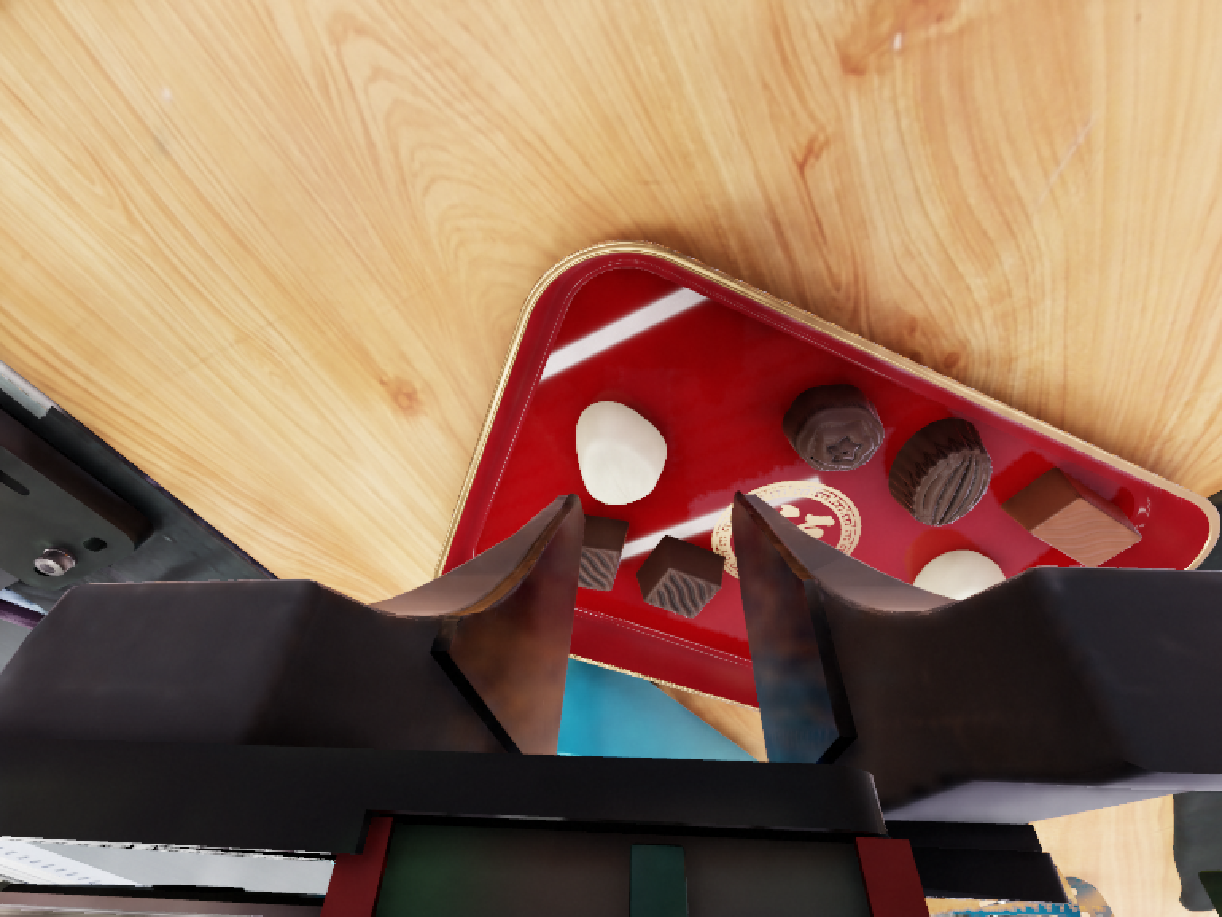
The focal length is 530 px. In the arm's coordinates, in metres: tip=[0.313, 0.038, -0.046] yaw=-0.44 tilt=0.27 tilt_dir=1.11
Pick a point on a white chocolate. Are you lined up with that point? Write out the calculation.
White chocolate: at (607, 465)
Where the gripper would land: (651, 420)
Offset right in the image ~ -0.014 m
Offset up in the image ~ -0.005 m
Image right, in the arm's axes = (cos(yaw), sin(yaw)) = (cos(-0.44), sin(-0.44)) = (0.905, -0.426)
Image up, in the arm's axes = (-sin(yaw), cos(yaw)) = (0.426, 0.905)
Move = offset right * image right + offset up * image up = -0.014 * (0.905, -0.426) + (-0.005) * (0.426, 0.905) = (-0.015, 0.001) m
Goal = tip + move = (0.313, 0.038) + (-0.015, 0.001) = (0.298, 0.039) m
Distance to move = sqrt((-0.015)**2 + 0.001**2) = 0.015 m
Lined up (within 0.02 m)? 0.015 < 0.02, so yes
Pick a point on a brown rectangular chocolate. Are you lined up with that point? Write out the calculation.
Brown rectangular chocolate: at (1078, 529)
Where the gripper would land: (651, 420)
Offset right in the image ~ 0.142 m
Offset up in the image ~ -0.038 m
Image right, in the arm's axes = (cos(yaw), sin(yaw)) = (cos(-0.44), sin(-0.44)) = (0.905, -0.426)
Image up, in the arm's axes = (-sin(yaw), cos(yaw)) = (0.426, 0.905)
Move = offset right * image right + offset up * image up = 0.142 * (0.905, -0.426) + (-0.038) * (0.426, 0.905) = (0.112, -0.095) m
Goal = tip + move = (0.313, 0.038) + (0.112, -0.095) = (0.425, -0.057) m
Distance to move = sqrt(0.112**2 + (-0.095)**2) = 0.147 m
Lined up (within 0.02 m)? 0.147 >= 0.02, so no
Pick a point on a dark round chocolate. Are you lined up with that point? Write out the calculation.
Dark round chocolate: at (821, 427)
Where the gripper would land: (651, 420)
Offset right in the image ~ 0.051 m
Offset up in the image ~ 0.005 m
Image right, in the arm's axes = (cos(yaw), sin(yaw)) = (cos(-0.44), sin(-0.44)) = (0.905, -0.426)
Image up, in the arm's axes = (-sin(yaw), cos(yaw)) = (0.426, 0.905)
Move = offset right * image right + offset up * image up = 0.051 * (0.905, -0.426) + 0.005 * (0.426, 0.905) = (0.048, -0.017) m
Goal = tip + move = (0.313, 0.038) + (0.048, -0.017) = (0.361, 0.021) m
Distance to move = sqrt(0.048**2 + (-0.017)**2) = 0.051 m
Lined up (within 0.02 m)? 0.051 >= 0.02, so no
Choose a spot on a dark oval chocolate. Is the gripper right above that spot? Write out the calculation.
Dark oval chocolate: at (950, 468)
Where the gripper would land: (651, 420)
Offset right in the image ~ 0.092 m
Offset up in the image ~ -0.011 m
Image right, in the arm's axes = (cos(yaw), sin(yaw)) = (cos(-0.44), sin(-0.44)) = (0.905, -0.426)
Image up, in the arm's axes = (-sin(yaw), cos(yaw)) = (0.426, 0.905)
Move = offset right * image right + offset up * image up = 0.092 * (0.905, -0.426) + (-0.011) * (0.426, 0.905) = (0.079, -0.049) m
Goal = tip + move = (0.313, 0.038) + (0.079, -0.049) = (0.392, -0.011) m
Distance to move = sqrt(0.079**2 + (-0.049)**2) = 0.093 m
Lined up (within 0.02 m)? 0.093 >= 0.02, so no
